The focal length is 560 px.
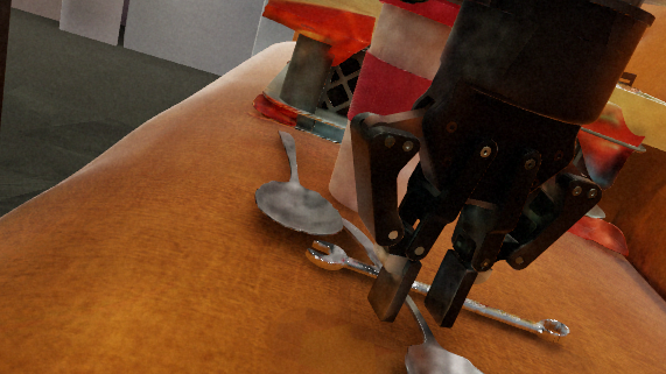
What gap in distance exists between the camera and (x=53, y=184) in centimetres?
125.1

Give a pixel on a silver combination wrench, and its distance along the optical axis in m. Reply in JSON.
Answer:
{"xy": [532, 327], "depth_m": 0.358}

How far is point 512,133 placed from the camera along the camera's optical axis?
0.262 m

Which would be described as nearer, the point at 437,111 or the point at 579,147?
the point at 437,111

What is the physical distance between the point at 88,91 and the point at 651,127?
5.936 ft

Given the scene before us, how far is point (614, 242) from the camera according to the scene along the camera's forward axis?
62.0 cm

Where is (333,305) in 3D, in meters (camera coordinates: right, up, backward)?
(0.000, -0.065, -0.311)

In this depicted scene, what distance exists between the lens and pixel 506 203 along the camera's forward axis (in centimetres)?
27.1

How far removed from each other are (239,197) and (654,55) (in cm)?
69.2

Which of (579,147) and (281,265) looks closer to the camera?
(281,265)

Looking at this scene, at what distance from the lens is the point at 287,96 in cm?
60.6

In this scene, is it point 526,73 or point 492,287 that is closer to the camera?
point 526,73

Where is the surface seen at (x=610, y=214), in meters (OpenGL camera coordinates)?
(0.333, -0.033, -0.697)

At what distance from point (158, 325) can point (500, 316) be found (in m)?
0.214

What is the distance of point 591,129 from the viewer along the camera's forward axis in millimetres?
586

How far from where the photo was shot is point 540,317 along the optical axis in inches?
15.42

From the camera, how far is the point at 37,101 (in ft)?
5.564
